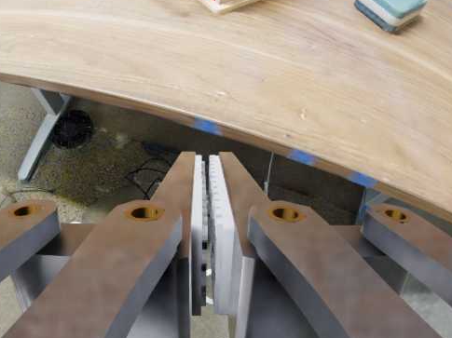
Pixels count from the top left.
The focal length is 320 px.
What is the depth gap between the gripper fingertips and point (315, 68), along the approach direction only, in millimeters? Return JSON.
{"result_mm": 259}
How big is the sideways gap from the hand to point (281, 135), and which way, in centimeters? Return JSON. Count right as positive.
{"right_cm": 7.6}
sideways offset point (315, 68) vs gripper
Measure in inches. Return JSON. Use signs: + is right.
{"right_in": 5.1}
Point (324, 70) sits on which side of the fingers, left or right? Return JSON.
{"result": "right"}
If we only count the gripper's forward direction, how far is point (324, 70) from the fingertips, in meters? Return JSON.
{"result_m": 0.259}
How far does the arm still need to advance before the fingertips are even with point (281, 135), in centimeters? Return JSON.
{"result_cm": 19.8}
